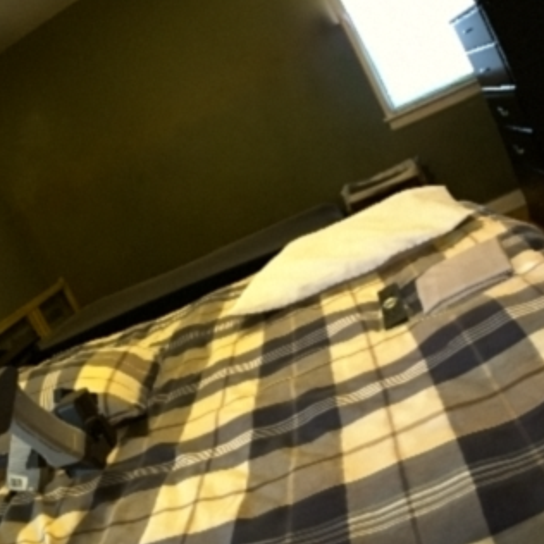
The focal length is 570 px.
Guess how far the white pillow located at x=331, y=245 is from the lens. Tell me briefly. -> 145.5 cm or so.
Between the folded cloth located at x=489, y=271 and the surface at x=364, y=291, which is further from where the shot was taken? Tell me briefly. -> That's the surface at x=364, y=291.
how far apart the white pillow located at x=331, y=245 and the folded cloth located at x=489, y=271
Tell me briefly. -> Straight line: 51.3 cm.
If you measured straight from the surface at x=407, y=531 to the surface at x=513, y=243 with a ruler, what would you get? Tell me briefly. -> About 72.3 cm apart.
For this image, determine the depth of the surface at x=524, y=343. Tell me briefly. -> The depth is 75.3 cm.
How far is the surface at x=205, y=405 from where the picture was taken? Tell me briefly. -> The depth is 112.9 cm.
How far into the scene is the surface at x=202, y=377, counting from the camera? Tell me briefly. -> That's 127.3 cm.
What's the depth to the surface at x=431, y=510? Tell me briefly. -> It's 56.0 cm away.
